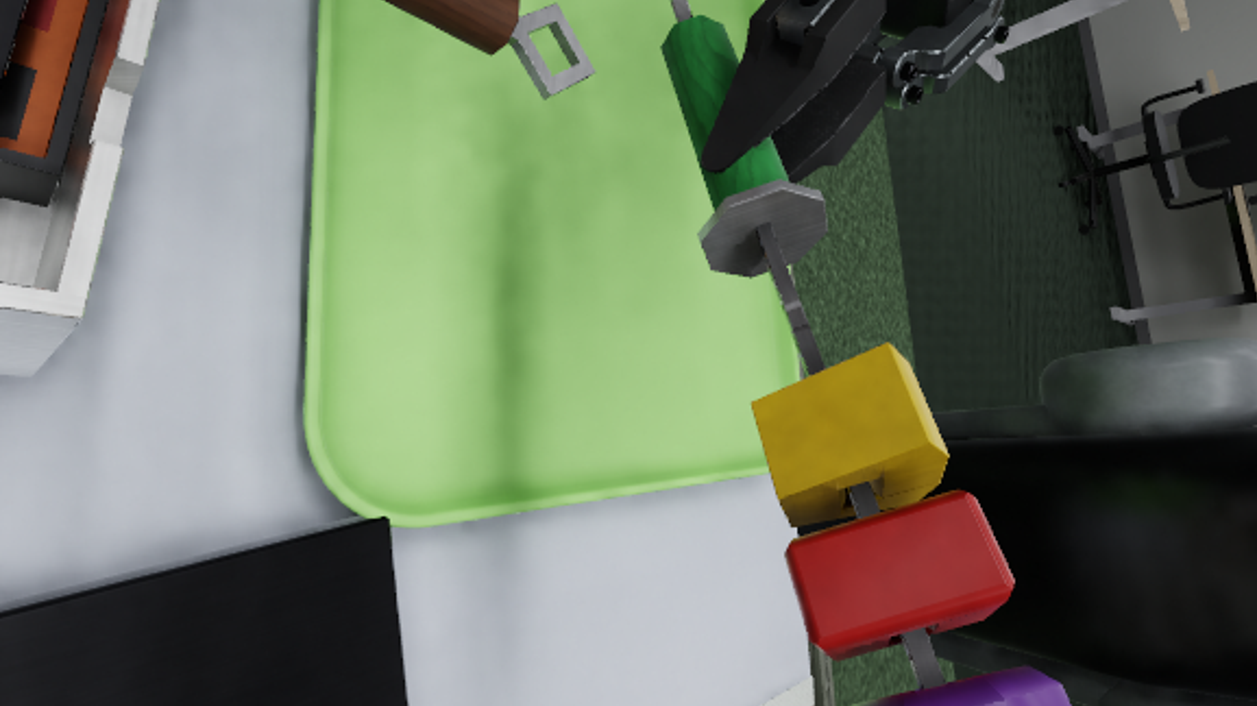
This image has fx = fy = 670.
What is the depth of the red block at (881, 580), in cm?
9.4
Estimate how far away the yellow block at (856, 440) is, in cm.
10.9
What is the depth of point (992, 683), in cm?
8.9
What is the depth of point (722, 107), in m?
0.15
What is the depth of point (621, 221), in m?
0.32
